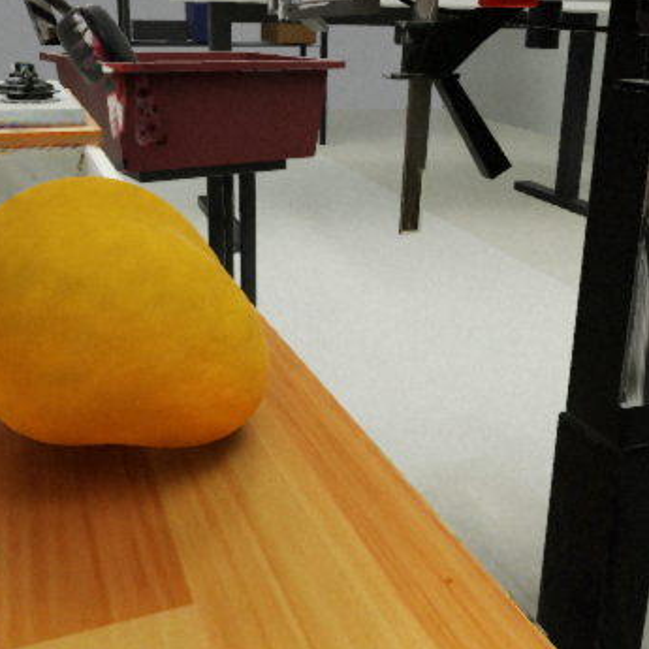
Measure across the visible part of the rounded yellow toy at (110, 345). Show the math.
Physical size ≈ 5.2 cm
Opposite edges: (110, 179), (110, 443)
Size in the image = 443 - 179 = 264 px
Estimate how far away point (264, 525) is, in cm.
14.3
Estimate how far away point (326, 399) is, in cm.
19.0
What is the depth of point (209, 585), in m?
0.13
